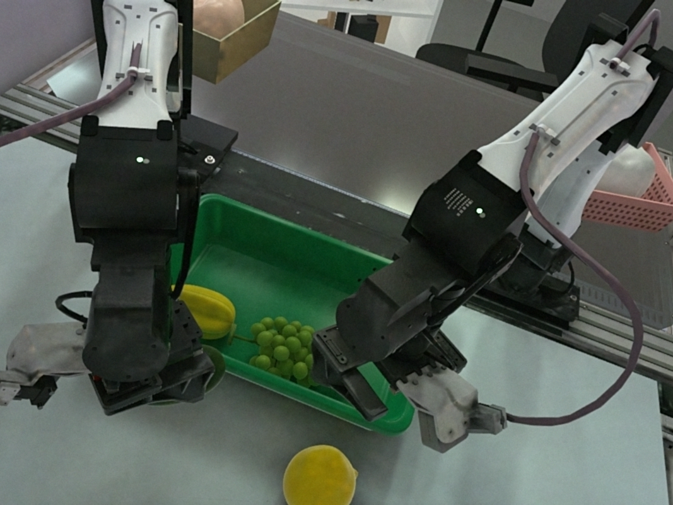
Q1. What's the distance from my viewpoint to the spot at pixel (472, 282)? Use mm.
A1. About 472 mm

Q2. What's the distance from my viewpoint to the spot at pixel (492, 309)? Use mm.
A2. About 879 mm

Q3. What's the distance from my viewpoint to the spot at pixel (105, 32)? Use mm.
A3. About 533 mm

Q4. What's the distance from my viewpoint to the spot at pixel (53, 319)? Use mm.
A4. About 738 mm

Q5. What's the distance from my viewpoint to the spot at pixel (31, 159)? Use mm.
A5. About 919 mm

